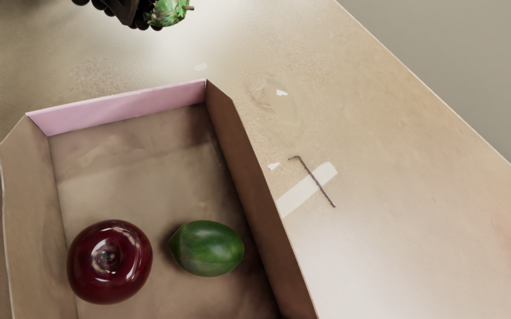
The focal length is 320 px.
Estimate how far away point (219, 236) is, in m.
0.330
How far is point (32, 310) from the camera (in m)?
0.250
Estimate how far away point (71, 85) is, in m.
0.429
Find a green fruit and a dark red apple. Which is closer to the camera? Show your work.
Green fruit: at (204, 257), depth ≈ 31.8 cm
Dark red apple: at (102, 273), depth ≈ 27.6 cm
Depths: 27.6 < 31.8
Closer to the camera: dark red apple
